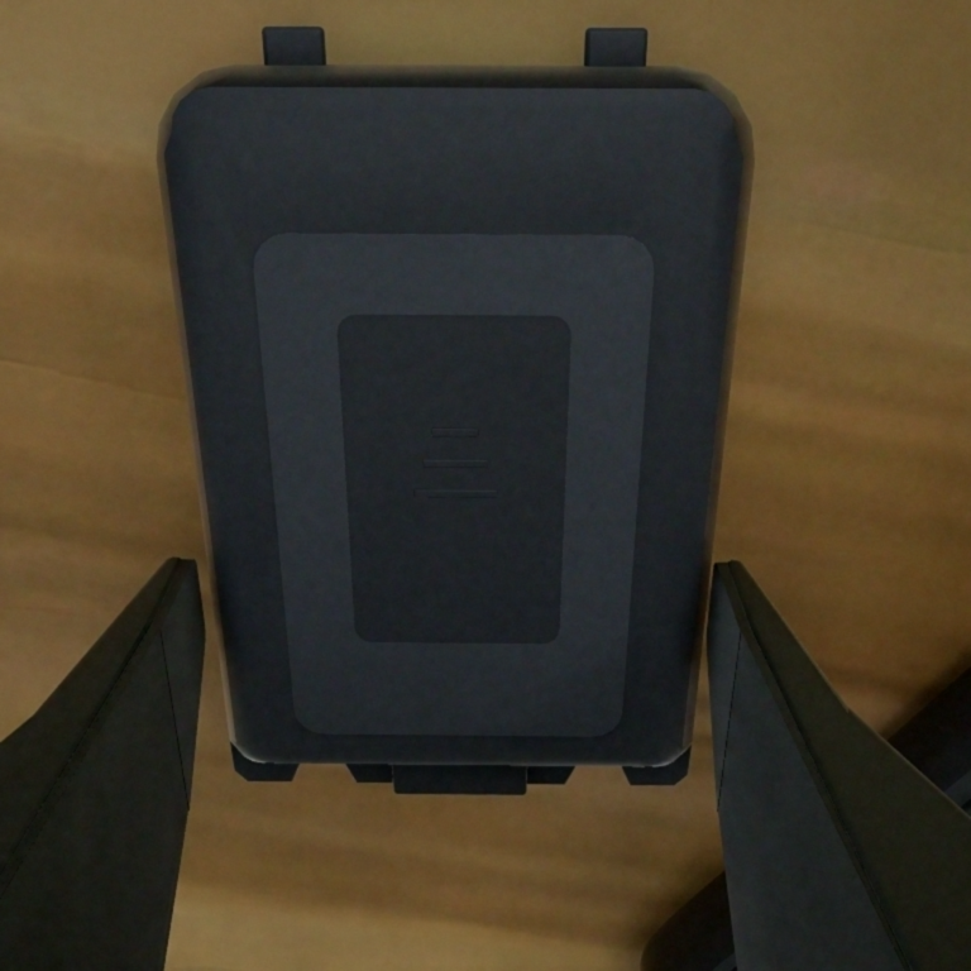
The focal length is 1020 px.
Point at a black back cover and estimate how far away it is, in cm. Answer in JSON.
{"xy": [431, 453], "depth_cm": 10.7}
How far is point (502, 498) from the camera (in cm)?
10.9
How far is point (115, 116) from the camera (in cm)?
14.2
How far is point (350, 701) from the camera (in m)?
0.121
